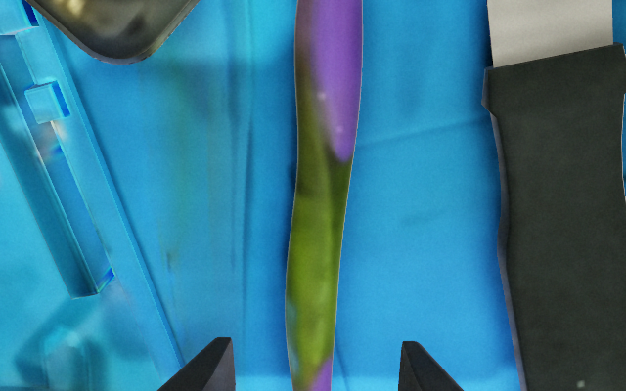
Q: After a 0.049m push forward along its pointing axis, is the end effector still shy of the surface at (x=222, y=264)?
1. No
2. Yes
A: 1
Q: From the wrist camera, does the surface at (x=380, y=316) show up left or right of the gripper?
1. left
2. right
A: 2
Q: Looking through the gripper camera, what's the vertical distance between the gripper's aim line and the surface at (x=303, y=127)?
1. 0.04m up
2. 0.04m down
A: 1
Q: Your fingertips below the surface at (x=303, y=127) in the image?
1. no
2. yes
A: 2
